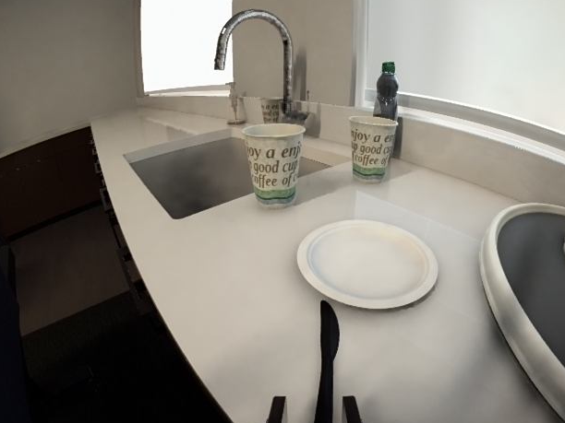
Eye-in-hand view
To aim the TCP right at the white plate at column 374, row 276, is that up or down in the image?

up

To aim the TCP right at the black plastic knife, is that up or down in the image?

down

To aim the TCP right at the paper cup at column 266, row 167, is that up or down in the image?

up

